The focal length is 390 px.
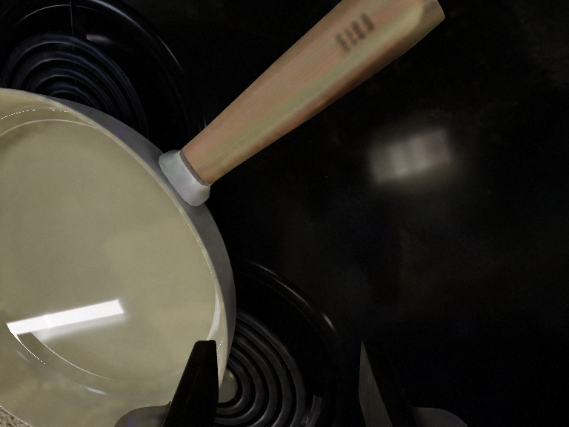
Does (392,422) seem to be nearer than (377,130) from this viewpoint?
Yes

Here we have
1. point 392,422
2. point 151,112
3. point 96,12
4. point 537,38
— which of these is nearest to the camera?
point 392,422

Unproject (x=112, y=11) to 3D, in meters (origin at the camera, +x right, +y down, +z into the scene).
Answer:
(-0.113, -0.133, 0.258)

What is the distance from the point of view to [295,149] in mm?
260

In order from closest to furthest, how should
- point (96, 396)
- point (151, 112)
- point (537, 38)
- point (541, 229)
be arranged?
1. point (537, 38)
2. point (541, 229)
3. point (151, 112)
4. point (96, 396)

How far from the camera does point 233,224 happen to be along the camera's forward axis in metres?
0.292

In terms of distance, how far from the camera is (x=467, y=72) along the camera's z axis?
21.8 cm

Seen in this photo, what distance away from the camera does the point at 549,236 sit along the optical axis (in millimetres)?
236

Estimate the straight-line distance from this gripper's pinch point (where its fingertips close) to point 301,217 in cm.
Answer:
15.7

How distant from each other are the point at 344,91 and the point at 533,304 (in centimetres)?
18.9

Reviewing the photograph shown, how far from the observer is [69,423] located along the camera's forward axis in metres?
0.342

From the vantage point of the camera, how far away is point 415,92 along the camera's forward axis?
22.9 centimetres

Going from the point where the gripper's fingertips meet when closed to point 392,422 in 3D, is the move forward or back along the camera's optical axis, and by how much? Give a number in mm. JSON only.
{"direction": "back", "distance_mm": 39}

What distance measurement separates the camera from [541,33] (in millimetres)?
203

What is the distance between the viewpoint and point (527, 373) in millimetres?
269

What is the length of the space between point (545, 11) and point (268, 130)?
0.154 meters

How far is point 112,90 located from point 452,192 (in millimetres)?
234

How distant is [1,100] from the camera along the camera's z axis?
257mm

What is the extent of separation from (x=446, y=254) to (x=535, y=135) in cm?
8.7

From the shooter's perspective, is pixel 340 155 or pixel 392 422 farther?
pixel 340 155

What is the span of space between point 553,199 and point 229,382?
0.274 m

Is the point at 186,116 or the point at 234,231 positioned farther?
the point at 234,231

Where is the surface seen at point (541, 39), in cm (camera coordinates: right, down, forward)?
(13.4, -9.1, 20.4)

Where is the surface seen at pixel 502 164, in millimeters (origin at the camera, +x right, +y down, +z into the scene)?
(128, -29, 229)

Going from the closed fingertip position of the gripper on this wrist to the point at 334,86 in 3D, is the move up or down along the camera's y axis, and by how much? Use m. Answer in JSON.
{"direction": "up", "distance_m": 0.107}

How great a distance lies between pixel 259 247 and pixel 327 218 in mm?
58

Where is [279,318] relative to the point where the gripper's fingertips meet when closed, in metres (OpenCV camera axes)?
(-0.005, 0.043, 0.215)
